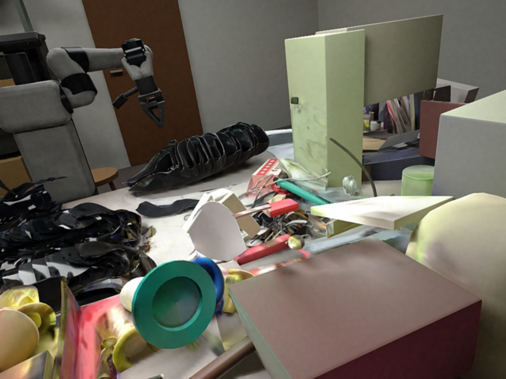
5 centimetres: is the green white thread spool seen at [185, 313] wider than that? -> Yes.
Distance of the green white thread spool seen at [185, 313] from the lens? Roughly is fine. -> About 36 centimetres.
